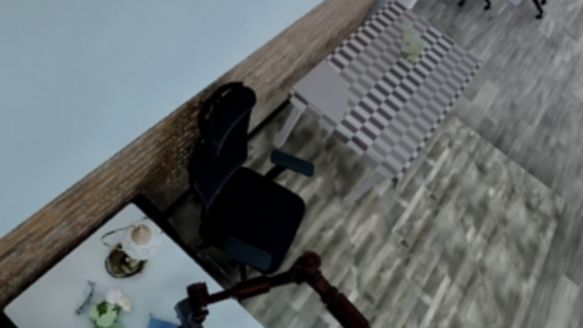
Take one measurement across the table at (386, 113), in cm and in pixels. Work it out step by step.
Physical span ≈ 80.3 cm
Edges: (318, 64), (426, 142)
Span in the image = sqrt((426 - 318)^2 + (142 - 64)^2) = 133 px
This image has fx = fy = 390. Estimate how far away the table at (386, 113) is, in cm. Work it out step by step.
Depth = focal length * physical span / span in the image = 390 * 80.3 / 133 = 235.5 cm
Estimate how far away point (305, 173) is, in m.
2.120
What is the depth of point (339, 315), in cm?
123.2
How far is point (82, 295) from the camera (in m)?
1.507
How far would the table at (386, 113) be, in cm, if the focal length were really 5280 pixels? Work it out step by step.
Depth = focal length * physical span / span in the image = 5280 * 80.3 / 133 = 3187.8 cm
